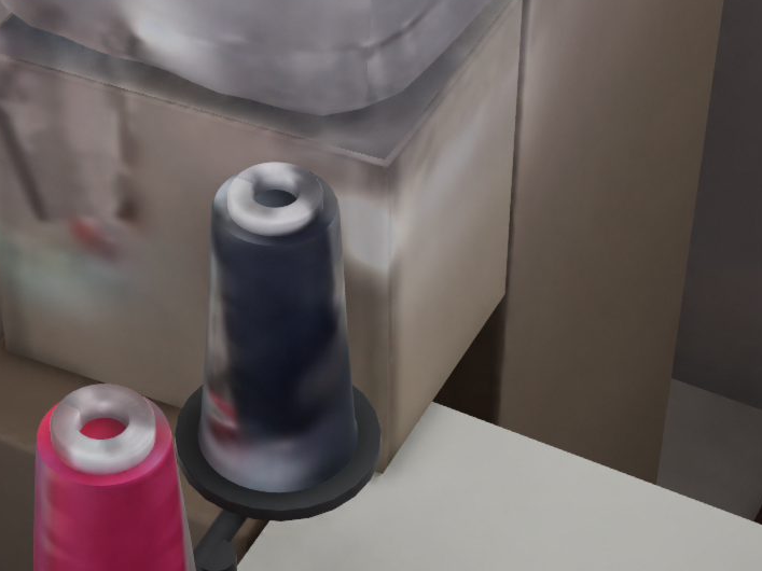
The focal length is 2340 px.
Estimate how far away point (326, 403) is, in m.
0.864
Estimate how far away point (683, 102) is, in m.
1.311
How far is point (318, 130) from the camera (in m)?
0.932
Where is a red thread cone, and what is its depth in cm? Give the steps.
Location: (99, 463)
Endpoints: (34, 520), (187, 520)
Span in pixels = 187 - 34 = 153 px
Real span ~ 5.1 cm
Depth = focal length * real span / span in pixels = 2340 * 5.1 / 153 = 78.0 cm
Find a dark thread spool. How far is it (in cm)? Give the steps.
Location: (295, 433)
Endpoints: (205, 327), (347, 327)
Span in pixels = 347 - 205 = 142 px
Real span ~ 5.2 cm
Depth = focal length * real span / span in pixels = 2340 * 5.2 / 142 = 85.7 cm
